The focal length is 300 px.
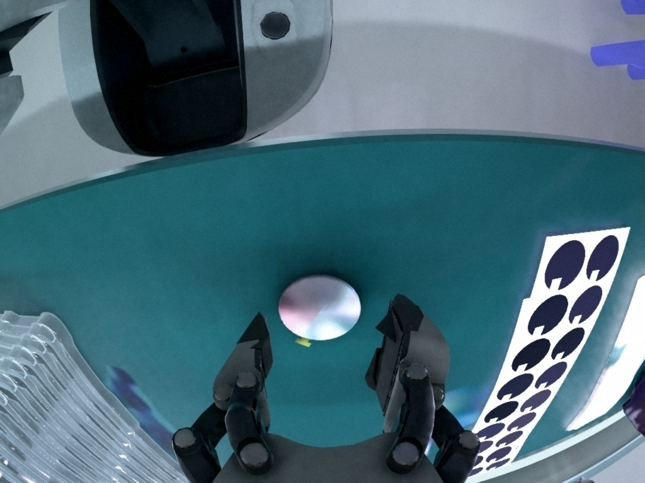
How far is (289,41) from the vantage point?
41.1 centimetres

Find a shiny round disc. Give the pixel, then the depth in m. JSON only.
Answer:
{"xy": [306, 315], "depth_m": 0.166}

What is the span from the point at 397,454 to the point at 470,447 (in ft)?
0.108

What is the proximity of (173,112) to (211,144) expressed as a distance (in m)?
0.136

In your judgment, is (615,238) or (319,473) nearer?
(319,473)

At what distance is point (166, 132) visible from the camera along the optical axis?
0.596m

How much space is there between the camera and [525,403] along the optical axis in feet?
0.735

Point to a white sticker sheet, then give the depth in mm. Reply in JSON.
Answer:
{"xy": [509, 409], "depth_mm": 225}

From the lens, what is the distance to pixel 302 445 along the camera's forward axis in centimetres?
7.6

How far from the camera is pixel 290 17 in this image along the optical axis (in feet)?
1.257

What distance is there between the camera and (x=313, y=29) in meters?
0.426

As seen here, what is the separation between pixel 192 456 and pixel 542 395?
1.030 ft

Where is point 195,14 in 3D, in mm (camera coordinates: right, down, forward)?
(-245, -439, 435)

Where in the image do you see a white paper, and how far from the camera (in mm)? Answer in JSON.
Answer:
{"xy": [609, 382], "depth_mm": 227}

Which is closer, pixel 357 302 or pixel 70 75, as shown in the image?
pixel 357 302

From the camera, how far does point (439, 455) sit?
85 millimetres

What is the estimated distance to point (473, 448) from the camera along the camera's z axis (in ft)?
0.255

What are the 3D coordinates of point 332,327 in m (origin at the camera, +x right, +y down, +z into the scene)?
(0.006, 0.050, 0.171)

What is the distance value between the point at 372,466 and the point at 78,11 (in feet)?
2.566

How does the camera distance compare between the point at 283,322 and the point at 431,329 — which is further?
the point at 283,322
